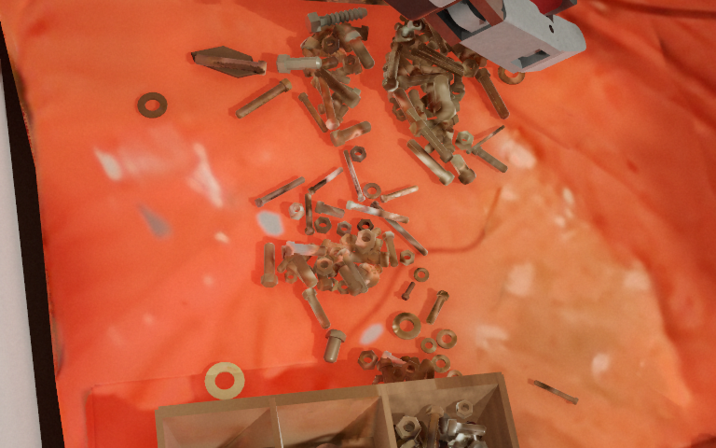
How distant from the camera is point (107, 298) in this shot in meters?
0.84

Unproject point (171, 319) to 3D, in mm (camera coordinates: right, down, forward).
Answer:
(-115, 59, 836)

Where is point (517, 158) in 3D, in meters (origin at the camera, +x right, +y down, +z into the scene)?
(0.107, -0.044, 0.908)

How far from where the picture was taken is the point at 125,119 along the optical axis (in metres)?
0.90

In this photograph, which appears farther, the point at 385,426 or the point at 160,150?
the point at 160,150

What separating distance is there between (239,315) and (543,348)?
0.19 metres

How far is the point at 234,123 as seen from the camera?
907 millimetres

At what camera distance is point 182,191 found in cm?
87.9

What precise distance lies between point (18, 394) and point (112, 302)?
0.12 metres

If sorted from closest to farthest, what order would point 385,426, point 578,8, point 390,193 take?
point 385,426
point 390,193
point 578,8

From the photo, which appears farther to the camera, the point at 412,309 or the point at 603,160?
the point at 603,160

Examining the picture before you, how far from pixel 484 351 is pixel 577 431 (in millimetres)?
74

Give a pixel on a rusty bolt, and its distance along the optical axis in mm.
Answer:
[441, 82], 908 mm

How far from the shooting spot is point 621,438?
2.687 ft

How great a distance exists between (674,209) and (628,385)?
130 mm

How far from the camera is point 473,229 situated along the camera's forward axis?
0.88 metres

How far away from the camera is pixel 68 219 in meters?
0.86

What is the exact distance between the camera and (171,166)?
0.89 meters
